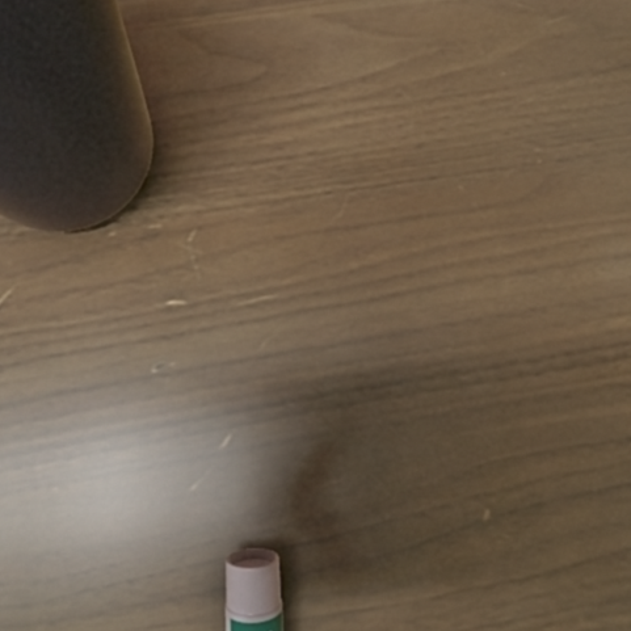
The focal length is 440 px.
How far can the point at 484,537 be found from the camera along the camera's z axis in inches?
6.28

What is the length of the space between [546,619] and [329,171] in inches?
6.89

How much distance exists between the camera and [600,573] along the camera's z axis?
162mm

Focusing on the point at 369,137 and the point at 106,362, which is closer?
the point at 106,362

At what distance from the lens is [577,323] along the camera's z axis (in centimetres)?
17.7

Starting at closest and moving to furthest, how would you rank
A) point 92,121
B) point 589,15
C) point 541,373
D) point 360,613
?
point 92,121
point 360,613
point 541,373
point 589,15

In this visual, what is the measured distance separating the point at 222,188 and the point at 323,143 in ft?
0.14

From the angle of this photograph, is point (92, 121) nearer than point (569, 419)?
Yes

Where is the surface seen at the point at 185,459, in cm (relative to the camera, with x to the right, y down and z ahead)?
(-4.6, 5.1, 15.1)

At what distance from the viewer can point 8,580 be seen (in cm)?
13.7

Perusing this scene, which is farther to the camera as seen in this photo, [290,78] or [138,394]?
[290,78]

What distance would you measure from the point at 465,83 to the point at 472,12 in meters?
0.03

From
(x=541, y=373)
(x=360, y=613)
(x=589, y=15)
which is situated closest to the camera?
(x=360, y=613)

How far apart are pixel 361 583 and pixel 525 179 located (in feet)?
0.53

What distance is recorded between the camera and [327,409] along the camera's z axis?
16.0 cm

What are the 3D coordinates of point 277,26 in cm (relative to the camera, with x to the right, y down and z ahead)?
(-1.7, -11.8, 18.3)

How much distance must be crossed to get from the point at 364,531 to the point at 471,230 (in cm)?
11.7

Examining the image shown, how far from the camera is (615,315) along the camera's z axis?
0.18 meters

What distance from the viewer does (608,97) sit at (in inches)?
7.65

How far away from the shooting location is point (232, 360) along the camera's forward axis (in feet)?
0.52

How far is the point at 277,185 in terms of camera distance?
0.563 feet

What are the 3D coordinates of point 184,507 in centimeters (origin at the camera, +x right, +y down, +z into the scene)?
(-4.6, 6.6, 14.8)

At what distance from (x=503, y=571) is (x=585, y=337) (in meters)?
0.09
